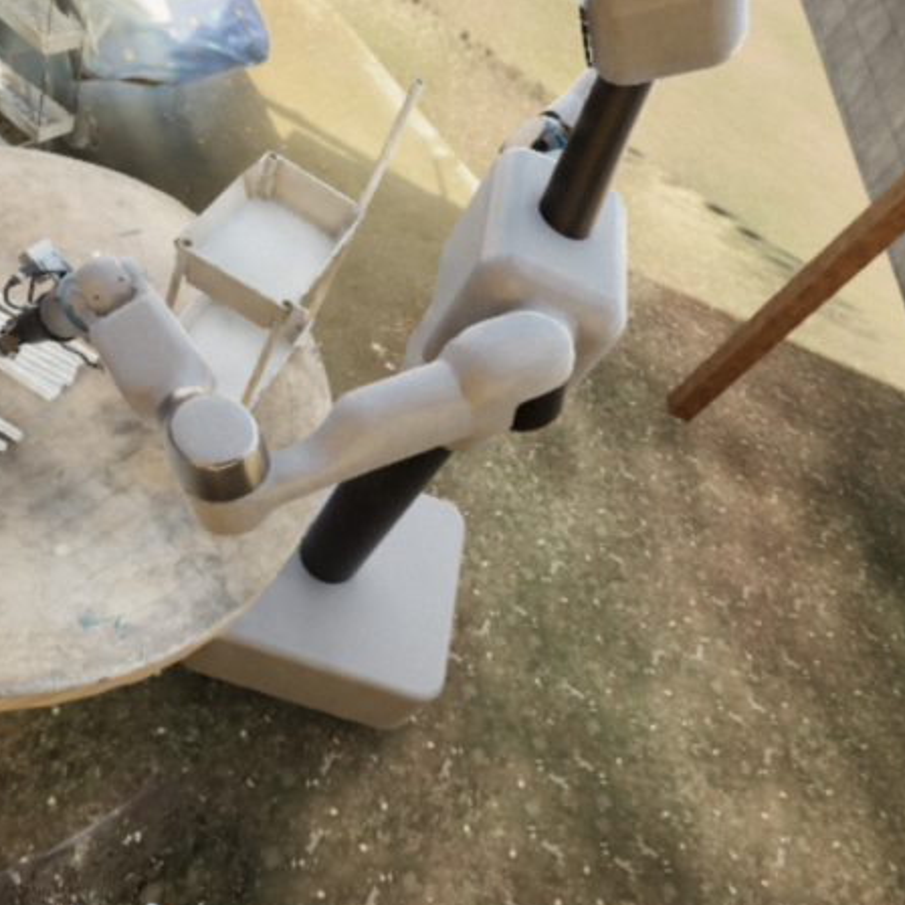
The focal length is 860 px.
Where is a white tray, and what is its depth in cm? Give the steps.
Location: (233, 237)
Edge pixels: (214, 200), (318, 278)
Span in the image = √((318 - 214)² + (278 - 200)²) = 130 px
Real span ≈ 18.6 cm
Distance from the camera = focal length · real span / span in the image = 860 · 18.6 / 130 = 123.0 cm
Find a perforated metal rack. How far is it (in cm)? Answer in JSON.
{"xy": [29, 9], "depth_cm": 202.4}
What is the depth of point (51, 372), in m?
1.31
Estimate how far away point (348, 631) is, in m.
1.67
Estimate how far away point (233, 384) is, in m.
1.44
